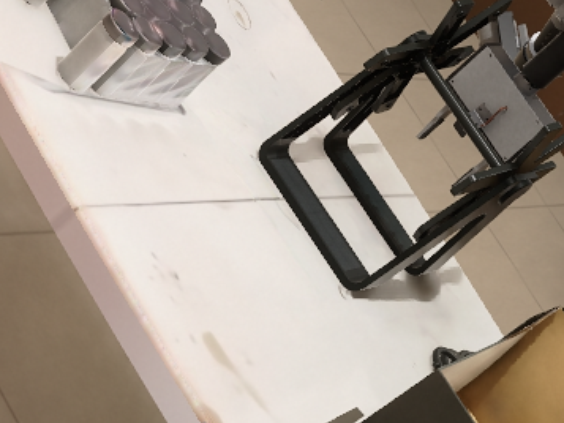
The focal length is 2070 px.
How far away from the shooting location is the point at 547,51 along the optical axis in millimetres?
2788

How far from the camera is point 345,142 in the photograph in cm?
280.1

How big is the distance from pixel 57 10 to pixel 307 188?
412mm

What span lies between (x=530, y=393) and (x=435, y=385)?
0.298 m

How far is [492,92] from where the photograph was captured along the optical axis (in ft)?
9.309

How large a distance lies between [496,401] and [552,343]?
0.094m

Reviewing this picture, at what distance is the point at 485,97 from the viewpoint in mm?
2843

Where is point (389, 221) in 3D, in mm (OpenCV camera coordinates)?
(143, 14, 2759)

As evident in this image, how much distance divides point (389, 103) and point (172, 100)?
330 mm

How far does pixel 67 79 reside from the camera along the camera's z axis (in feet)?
7.800

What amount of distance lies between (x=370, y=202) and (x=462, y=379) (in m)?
0.456

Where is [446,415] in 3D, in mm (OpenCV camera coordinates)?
(164, 204, 2067)

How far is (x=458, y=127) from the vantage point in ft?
9.311

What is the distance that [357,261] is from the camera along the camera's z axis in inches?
103.22

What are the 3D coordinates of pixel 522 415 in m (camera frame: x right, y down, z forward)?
(0.271, 0.231, 2.342)

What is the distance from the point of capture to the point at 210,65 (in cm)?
249.5

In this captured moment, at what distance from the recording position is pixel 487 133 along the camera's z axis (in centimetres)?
284.6
